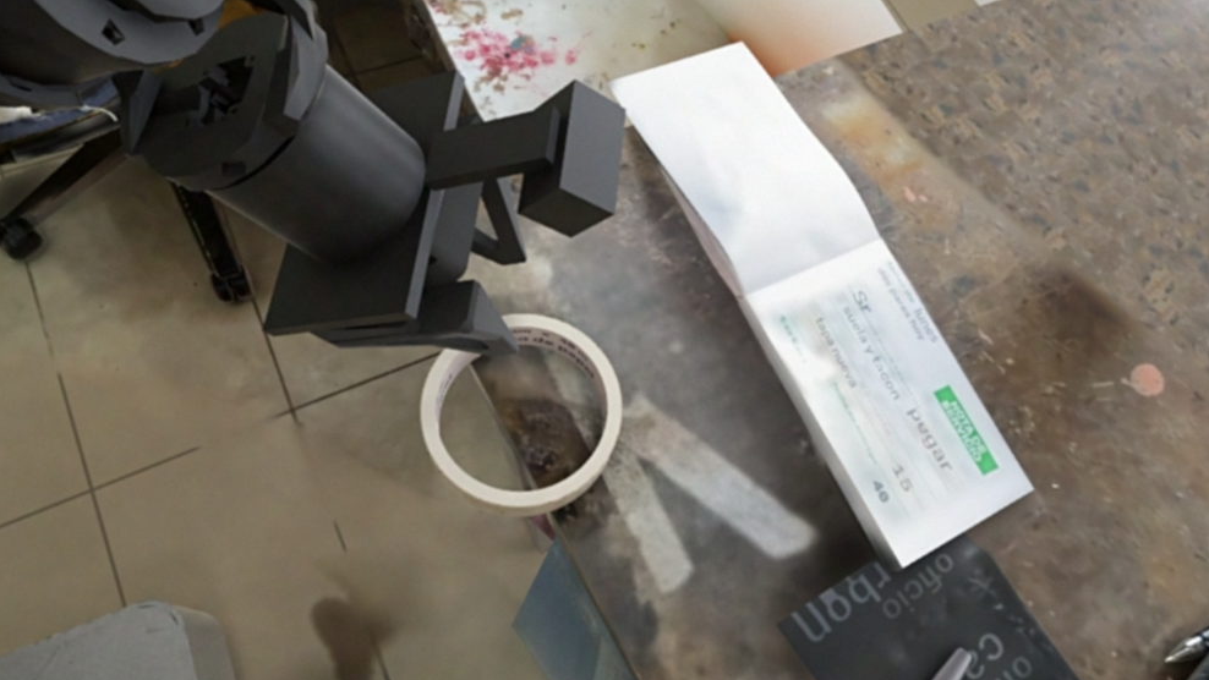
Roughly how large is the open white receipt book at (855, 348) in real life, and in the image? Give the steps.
True size ≈ 32.3 cm
Edge pixels: (689, 57), (961, 532)
Size in pixels = √((961 − 689)² + (532 − 57)²) = 547 px
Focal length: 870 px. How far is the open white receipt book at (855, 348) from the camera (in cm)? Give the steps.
Distance = focal length × true size / size in pixels = 870 × 32.3 / 547 = 51.4 cm
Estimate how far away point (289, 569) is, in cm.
141.4
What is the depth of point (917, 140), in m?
0.56
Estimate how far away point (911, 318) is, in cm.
49.2
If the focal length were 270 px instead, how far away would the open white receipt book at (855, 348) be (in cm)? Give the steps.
Distance = focal length × true size / size in pixels = 270 × 32.3 / 547 = 15.9 cm
